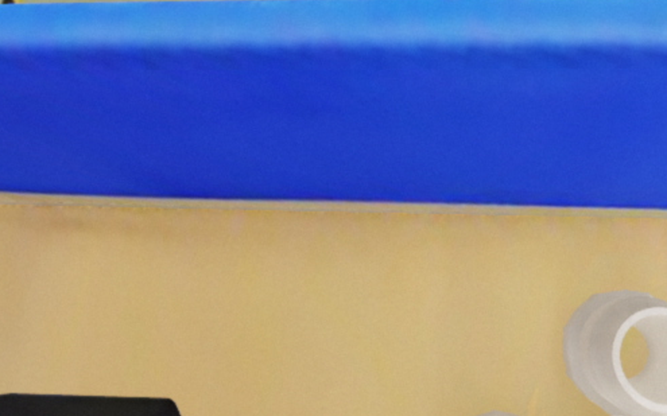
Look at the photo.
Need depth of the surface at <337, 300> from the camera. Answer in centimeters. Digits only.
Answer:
21.7
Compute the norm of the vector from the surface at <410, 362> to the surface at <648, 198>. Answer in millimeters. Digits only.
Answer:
113
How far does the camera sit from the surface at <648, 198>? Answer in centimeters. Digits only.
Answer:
16.1
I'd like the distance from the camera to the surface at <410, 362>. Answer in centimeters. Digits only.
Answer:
20.1
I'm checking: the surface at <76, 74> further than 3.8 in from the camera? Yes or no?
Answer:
yes
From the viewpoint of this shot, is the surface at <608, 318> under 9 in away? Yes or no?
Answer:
yes
